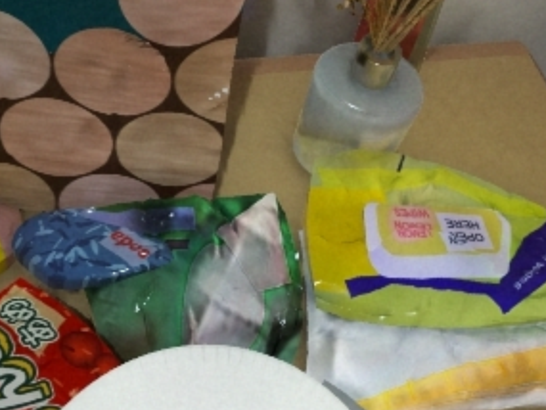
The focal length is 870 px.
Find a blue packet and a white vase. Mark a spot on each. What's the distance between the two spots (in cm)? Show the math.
Blue packet: pixel (100, 255), depth ~ 52.5 cm
White vase: pixel (364, 85), depth ~ 57.9 cm
Offset in the image plane ~ 20.3 cm
Depth offset = 57.9 - 52.5 = 5.4 cm
Total distance = sqrt(offset in the image plane**2 + depth offset**2) = sqrt(20.3**2 + 5.4**2) = 21.0 cm
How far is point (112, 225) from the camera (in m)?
0.541
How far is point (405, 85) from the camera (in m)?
0.592
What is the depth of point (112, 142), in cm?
53.9
